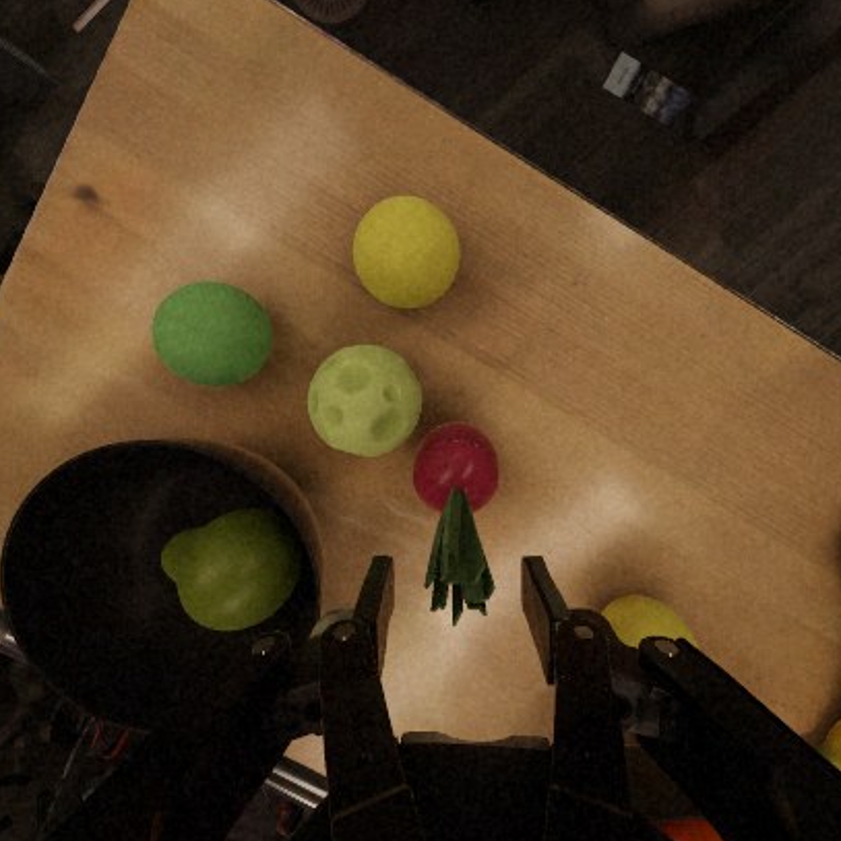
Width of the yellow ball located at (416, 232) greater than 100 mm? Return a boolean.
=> False
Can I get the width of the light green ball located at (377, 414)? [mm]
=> Looks like 61 mm.
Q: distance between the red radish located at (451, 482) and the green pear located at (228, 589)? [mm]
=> Approximately 130 mm.
